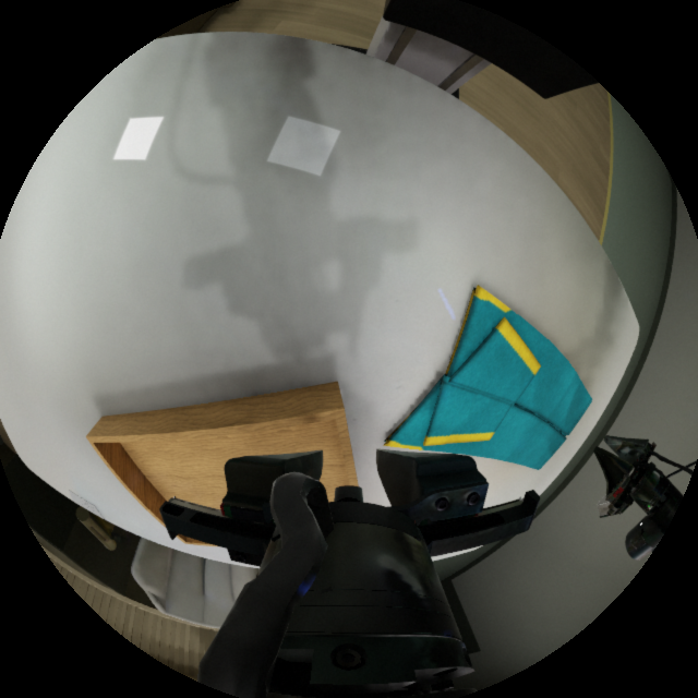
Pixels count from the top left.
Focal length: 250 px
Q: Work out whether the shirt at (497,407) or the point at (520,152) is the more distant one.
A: shirt at (497,407)
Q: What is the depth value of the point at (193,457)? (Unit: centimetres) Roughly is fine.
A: 22
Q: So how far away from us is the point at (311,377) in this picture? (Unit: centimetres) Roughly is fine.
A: 21
